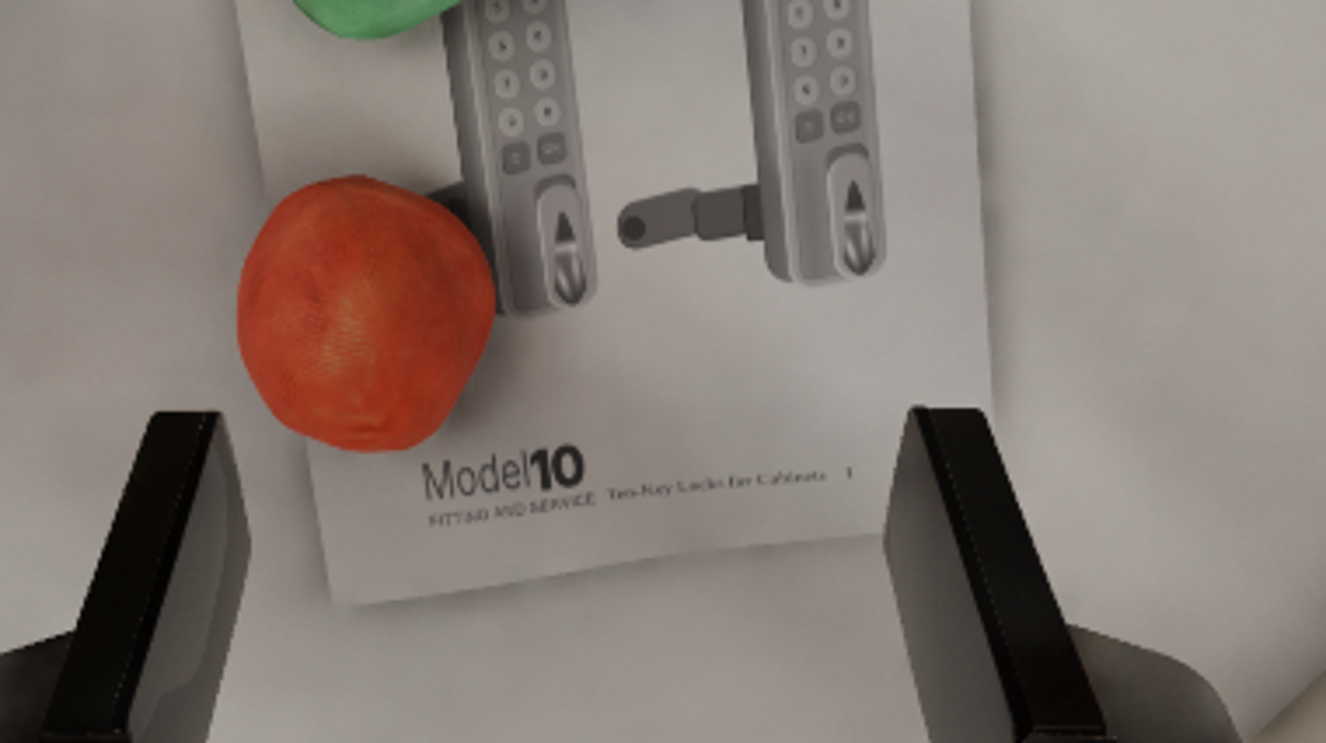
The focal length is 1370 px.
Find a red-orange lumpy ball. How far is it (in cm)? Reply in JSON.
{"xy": [378, 329], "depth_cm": 24.8}
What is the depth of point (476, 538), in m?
0.301
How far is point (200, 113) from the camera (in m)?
0.291
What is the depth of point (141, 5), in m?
0.287
